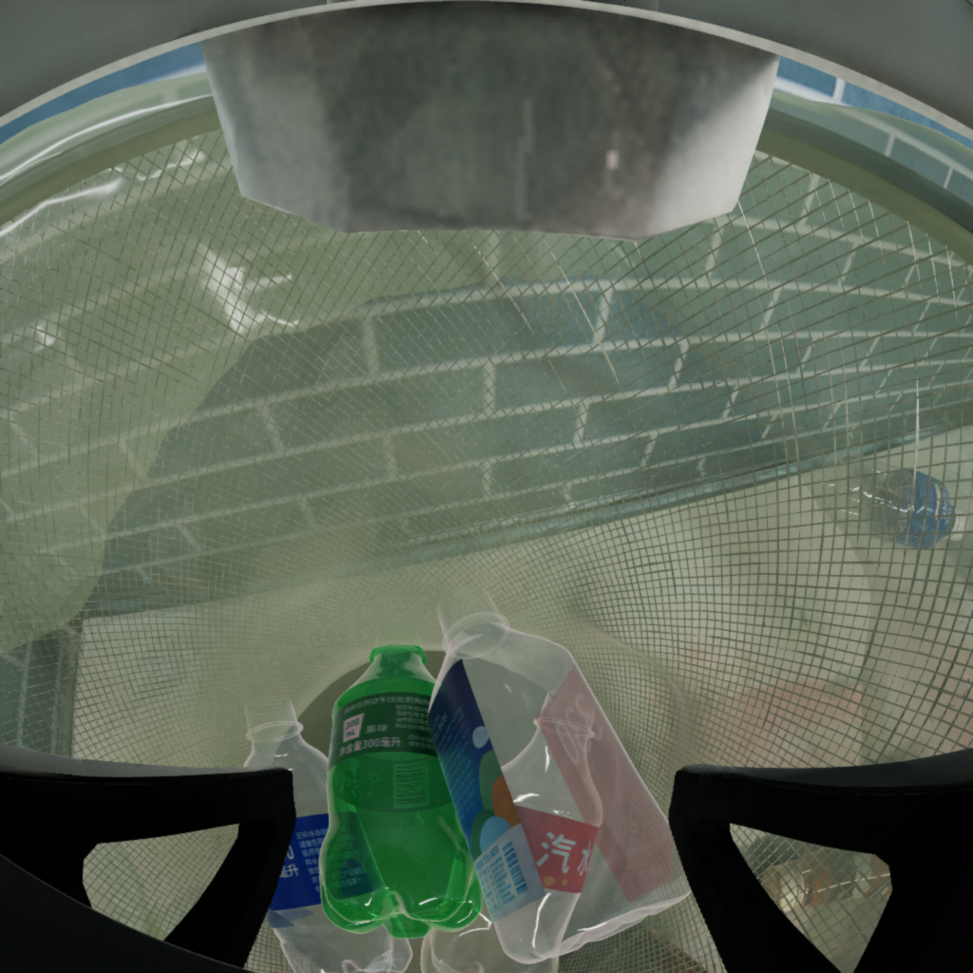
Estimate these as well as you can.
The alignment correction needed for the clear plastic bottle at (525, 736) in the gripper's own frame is 1.2 centimeters right and 1.1 centimeters down.
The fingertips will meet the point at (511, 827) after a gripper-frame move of 0.7 centimeters right, 3.2 centimeters down and 4.2 centimeters forward.
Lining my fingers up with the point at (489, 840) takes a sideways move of 0.1 centimeters right.
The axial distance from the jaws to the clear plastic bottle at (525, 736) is 6.3 centimeters.
